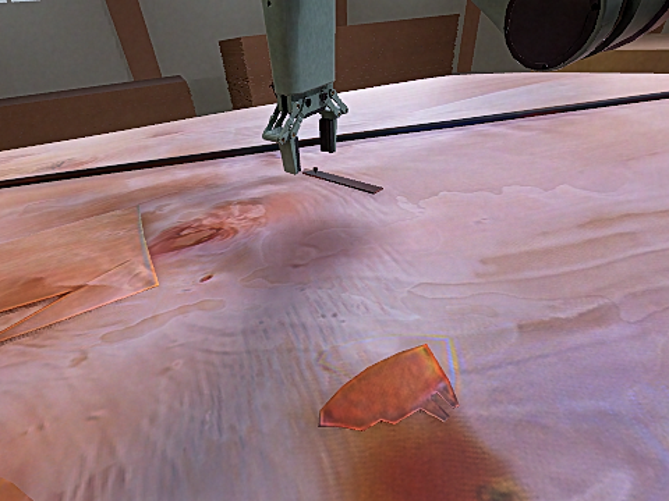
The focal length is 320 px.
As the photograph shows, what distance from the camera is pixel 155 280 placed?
0.32 m

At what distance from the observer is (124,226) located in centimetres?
41.2

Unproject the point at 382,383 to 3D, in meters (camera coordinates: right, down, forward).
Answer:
(0.033, 0.098, 0.235)

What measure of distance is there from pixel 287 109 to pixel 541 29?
0.27m

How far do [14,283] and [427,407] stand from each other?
17.11 inches

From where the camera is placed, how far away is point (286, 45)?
13.60 inches

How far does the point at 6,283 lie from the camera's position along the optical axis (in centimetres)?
32.3

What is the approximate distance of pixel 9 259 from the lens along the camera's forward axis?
362mm

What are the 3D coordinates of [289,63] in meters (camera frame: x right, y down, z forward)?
(-0.055, -0.212, 0.357)

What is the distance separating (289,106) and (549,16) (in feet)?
0.87

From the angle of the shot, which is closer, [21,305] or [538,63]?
[538,63]

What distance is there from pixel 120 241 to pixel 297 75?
298 mm

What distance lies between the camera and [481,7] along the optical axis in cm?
25.0

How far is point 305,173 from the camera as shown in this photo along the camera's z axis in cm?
54.7

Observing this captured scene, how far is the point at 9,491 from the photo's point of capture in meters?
0.18

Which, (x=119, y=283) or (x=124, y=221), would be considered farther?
(x=124, y=221)

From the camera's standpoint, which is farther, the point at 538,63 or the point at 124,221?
the point at 124,221
